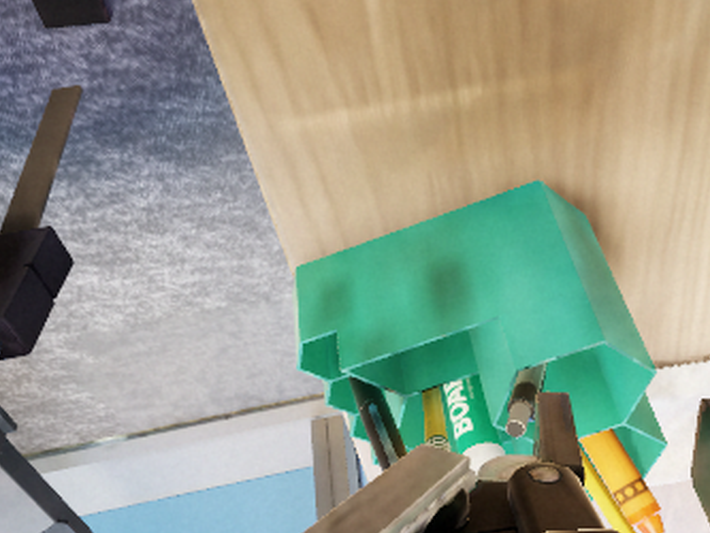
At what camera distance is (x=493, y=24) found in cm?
25.6

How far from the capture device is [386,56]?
261 mm

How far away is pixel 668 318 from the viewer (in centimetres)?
36.0

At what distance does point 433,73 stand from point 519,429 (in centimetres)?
12.5

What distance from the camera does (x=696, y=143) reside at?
29.2 cm

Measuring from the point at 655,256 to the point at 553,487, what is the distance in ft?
0.799

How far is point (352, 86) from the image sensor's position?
26.8cm

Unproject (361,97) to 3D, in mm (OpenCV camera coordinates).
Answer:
(4, -57, 270)

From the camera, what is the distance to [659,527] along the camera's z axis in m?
0.280

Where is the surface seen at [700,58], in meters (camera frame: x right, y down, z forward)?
(0.124, -0.075, 0.267)

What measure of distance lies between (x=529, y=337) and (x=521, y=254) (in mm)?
39

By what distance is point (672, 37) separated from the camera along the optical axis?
0.262m

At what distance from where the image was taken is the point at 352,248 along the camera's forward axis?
31.3 centimetres

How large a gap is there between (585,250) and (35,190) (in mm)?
299
